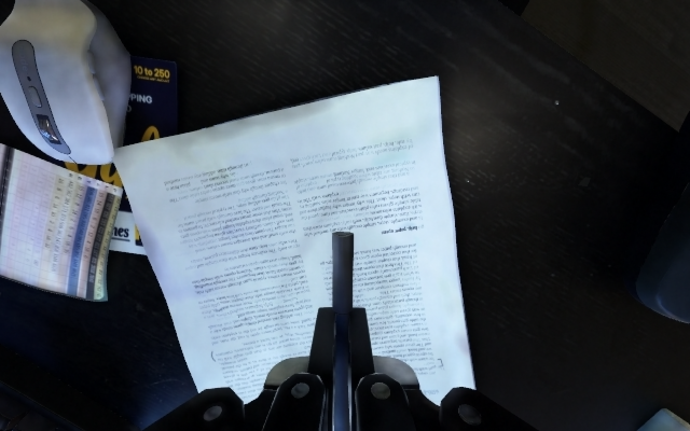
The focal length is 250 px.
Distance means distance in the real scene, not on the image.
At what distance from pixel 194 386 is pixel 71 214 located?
0.537 feet

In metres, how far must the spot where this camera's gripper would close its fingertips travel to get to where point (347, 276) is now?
0.026

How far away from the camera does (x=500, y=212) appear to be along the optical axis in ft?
0.593

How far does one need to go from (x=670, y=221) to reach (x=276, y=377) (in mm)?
234

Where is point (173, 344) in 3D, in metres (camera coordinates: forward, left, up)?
(0.208, 0.141, -0.105)

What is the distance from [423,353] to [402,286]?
0.193 ft

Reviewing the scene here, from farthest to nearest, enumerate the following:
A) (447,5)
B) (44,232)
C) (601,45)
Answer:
1. (601,45)
2. (44,232)
3. (447,5)

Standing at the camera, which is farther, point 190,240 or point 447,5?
point 190,240

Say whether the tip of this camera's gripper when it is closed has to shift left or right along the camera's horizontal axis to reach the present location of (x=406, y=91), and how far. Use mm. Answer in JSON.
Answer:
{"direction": "right", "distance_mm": 40}

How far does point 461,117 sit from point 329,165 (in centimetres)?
9.4

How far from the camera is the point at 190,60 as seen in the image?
0.168m

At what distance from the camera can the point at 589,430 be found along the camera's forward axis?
212mm

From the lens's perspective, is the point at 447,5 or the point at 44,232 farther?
the point at 44,232

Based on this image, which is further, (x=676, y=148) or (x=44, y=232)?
(x=44, y=232)

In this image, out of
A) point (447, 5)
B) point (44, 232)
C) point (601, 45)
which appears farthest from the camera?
point (601, 45)

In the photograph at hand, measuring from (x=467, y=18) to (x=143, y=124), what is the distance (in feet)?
0.732

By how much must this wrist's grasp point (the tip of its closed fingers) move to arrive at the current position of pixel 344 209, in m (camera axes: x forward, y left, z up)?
(0.074, -0.001, 0.052)

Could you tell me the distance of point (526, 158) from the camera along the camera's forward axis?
174 mm

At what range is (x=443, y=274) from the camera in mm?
185

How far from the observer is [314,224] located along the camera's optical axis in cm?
18.3

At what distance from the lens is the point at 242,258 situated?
0.622 ft

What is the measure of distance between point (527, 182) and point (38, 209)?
1.136ft

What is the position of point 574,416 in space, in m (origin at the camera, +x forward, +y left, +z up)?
(0.210, -0.189, -0.166)

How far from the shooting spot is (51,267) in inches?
7.49

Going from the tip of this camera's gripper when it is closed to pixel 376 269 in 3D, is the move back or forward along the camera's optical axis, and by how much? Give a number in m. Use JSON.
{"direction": "forward", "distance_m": 0.082}

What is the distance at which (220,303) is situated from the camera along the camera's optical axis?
0.195m

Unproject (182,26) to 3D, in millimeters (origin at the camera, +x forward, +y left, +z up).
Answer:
(165, 105, 122)
